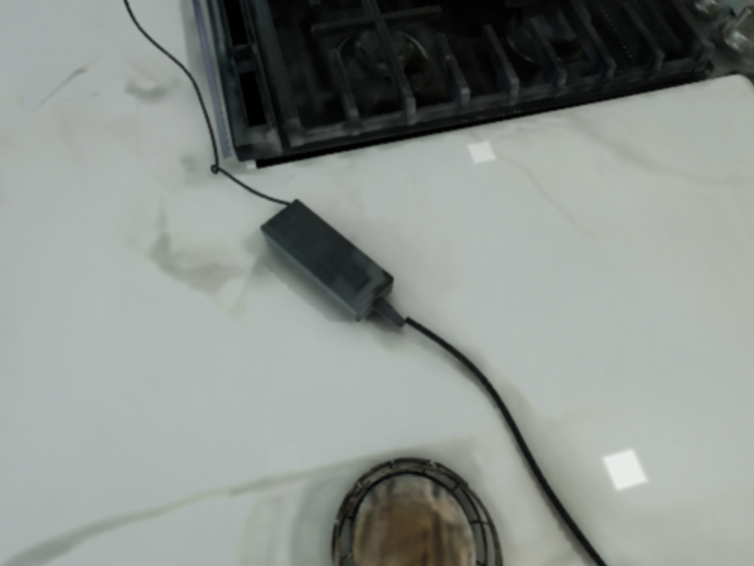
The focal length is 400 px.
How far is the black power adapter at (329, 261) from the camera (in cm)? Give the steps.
Physical size ≈ 15.2 cm
Edge pixels: (275, 215), (404, 324)
Size in the image = √((404 - 275)² + (324 - 215)²) = 169 px
Distance from the camera = focal length · physical size / size in the image = 400 · 15.2 / 169 = 36.0 cm
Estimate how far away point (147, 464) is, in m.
0.321
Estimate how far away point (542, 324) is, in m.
0.369
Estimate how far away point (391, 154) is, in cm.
42.8
